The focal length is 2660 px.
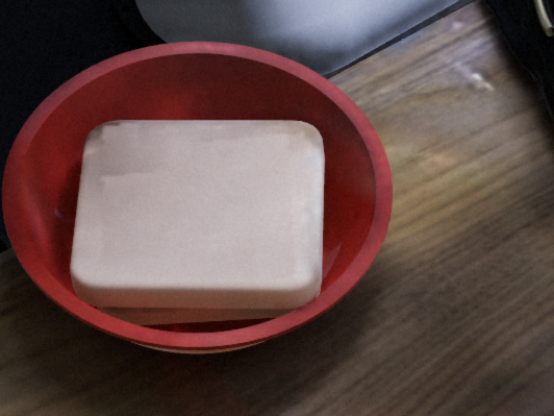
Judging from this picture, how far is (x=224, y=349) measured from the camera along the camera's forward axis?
1105 mm

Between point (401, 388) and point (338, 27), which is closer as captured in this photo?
point (401, 388)

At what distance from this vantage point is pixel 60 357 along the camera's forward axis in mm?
1132

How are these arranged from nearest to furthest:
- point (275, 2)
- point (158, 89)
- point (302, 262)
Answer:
point (302, 262), point (158, 89), point (275, 2)

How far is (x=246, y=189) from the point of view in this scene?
112.6 cm

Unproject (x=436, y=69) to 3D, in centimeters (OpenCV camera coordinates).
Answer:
(7.4, -6.4, 123.6)

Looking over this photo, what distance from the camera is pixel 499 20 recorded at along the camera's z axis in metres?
1.241

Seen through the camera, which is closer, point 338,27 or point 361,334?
point 361,334

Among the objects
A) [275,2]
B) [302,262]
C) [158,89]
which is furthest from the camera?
[275,2]

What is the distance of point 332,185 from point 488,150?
83 millimetres

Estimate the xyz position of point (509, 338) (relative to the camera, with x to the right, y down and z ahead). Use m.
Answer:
(0.100, 0.056, 1.141)

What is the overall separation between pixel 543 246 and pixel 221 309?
15.7cm

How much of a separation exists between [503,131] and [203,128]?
0.482 feet

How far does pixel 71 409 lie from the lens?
1116mm

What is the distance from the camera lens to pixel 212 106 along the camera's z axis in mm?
1190

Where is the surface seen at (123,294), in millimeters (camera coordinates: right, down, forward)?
(-63, 36, 1096)

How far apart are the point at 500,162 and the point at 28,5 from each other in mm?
746

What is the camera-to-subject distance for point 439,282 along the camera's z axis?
3.804 ft

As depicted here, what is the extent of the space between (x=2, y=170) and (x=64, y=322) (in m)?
0.658

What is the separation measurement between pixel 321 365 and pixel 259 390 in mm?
29

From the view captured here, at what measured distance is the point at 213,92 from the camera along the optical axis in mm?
1188

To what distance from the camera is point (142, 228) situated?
1.114 metres
